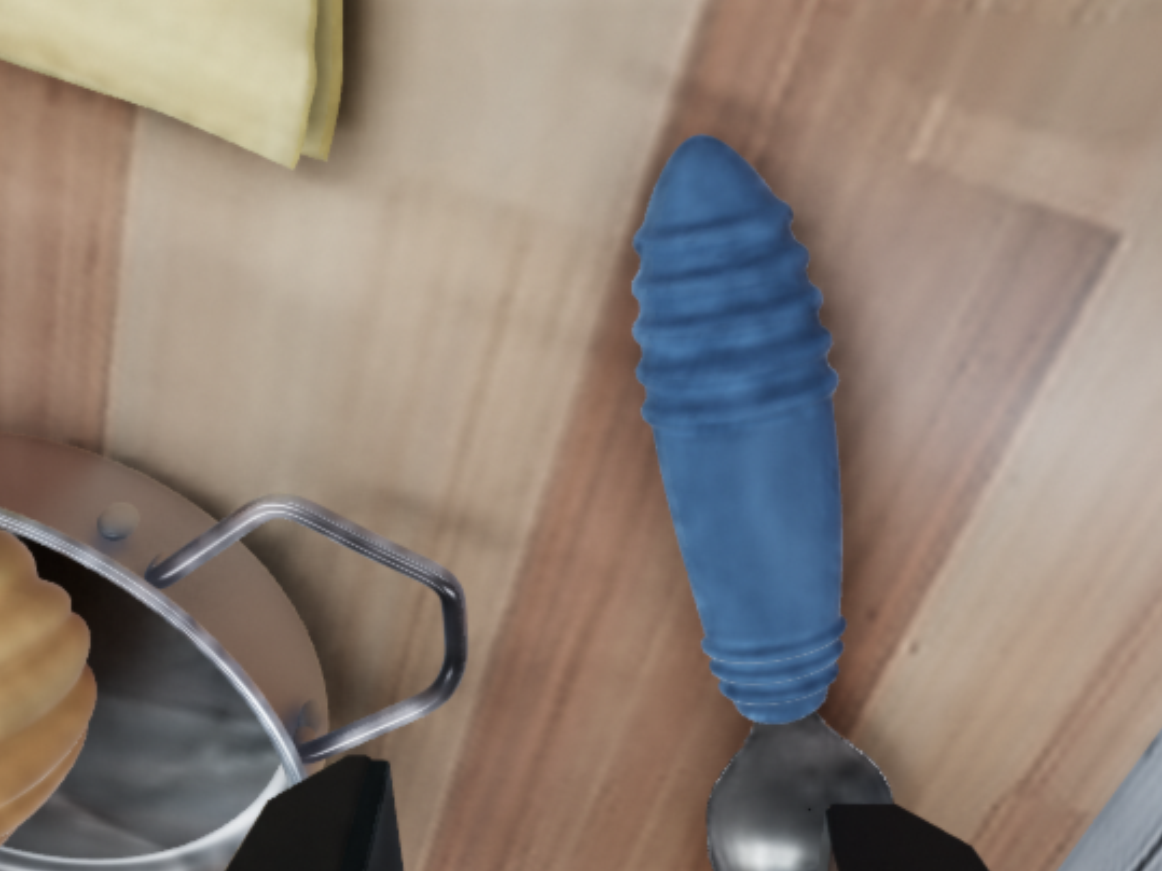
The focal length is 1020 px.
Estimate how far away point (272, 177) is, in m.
0.12
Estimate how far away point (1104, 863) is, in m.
0.17
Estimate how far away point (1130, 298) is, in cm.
13.2
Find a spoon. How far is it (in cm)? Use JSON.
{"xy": [718, 389], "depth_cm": 12.0}
